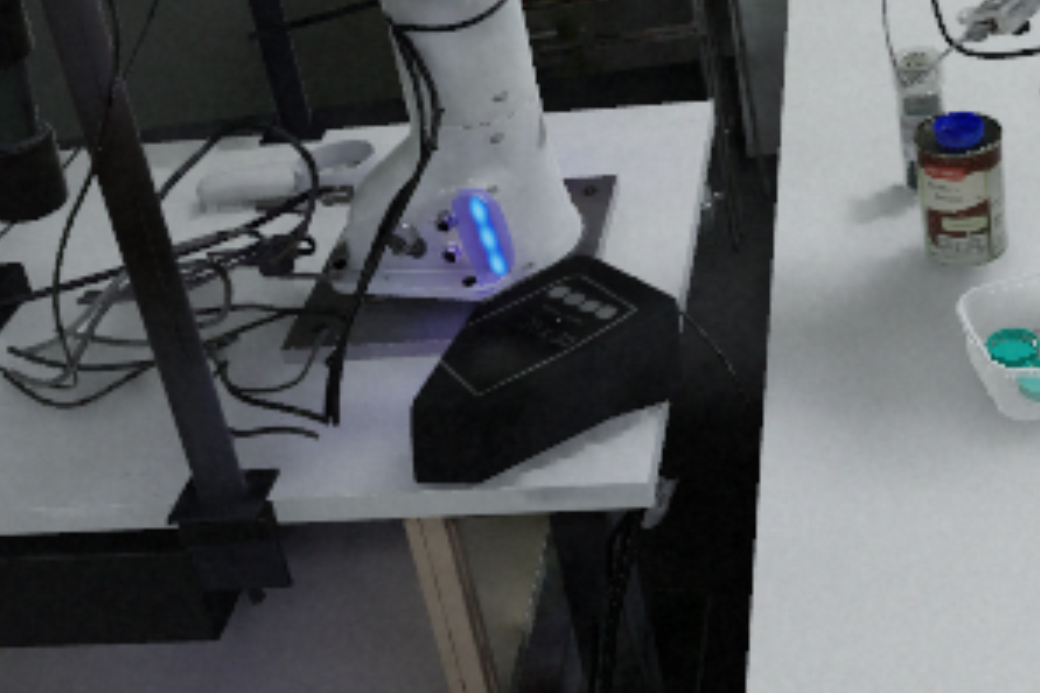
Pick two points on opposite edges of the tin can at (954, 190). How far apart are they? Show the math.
Physical span ~ 7.2 cm
Opposite edges: (917, 194), (1004, 186)
Apparent span = sqrt((1004 - 917)**2 + (194 - 186)**2) = 87 px
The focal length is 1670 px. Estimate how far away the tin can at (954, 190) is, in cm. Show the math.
Distance = focal length * physical span / apparent span = 1670 * 7.2 / 87 = 138.2 cm
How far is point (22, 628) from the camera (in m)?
1.55
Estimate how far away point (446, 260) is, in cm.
139.9
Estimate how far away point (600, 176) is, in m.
1.58
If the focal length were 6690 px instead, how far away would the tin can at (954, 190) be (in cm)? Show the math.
Distance = focal length * physical span / apparent span = 6690 * 7.2 / 87 = 553.7 cm
